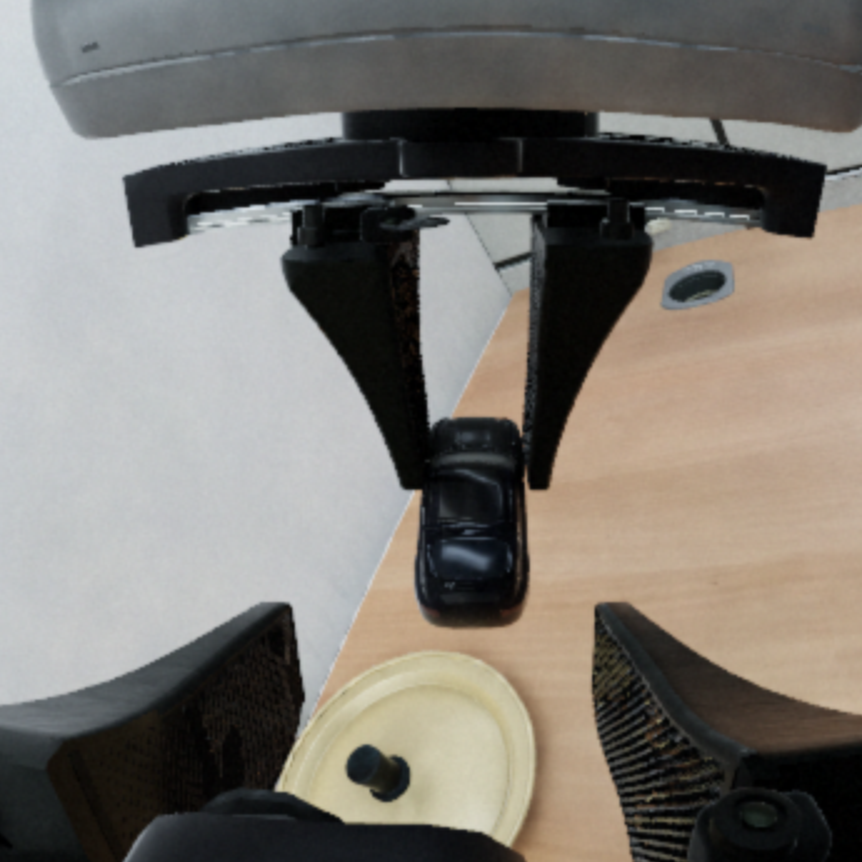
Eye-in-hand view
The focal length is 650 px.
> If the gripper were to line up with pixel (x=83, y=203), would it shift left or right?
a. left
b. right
a. left
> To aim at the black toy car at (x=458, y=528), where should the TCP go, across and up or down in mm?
1 mm to the right; 12 mm up
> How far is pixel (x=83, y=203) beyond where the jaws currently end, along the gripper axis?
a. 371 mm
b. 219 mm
b. 219 mm
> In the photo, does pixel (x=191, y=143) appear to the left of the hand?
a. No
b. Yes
b. Yes
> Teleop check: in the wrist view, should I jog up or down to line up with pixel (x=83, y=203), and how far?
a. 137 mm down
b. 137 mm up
b. 137 mm up
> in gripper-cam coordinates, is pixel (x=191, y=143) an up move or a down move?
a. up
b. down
a. up
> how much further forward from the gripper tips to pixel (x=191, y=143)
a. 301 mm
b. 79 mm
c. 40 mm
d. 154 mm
a. 301 mm
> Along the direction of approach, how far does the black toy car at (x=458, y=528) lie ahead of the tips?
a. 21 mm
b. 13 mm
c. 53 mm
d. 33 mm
d. 33 mm
